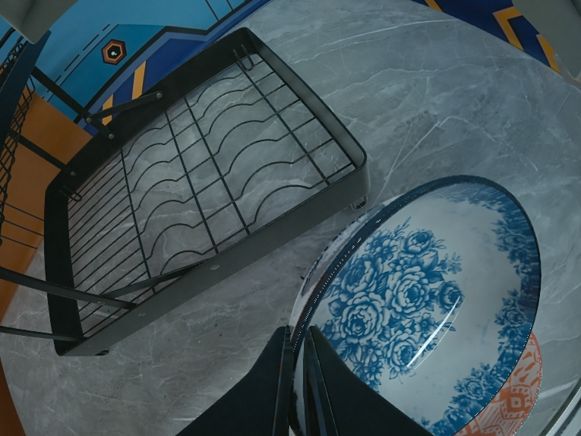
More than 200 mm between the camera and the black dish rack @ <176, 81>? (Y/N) Y
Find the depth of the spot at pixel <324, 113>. approximately 264 mm
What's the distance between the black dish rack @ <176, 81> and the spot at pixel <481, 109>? approximately 399 mm
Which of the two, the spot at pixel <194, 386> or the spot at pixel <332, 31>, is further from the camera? the spot at pixel <332, 31>
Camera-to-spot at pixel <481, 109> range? approximately 281 mm
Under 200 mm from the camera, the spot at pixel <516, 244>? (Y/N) Y
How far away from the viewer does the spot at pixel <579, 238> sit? approximately 202 mm
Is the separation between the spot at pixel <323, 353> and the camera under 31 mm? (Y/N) N
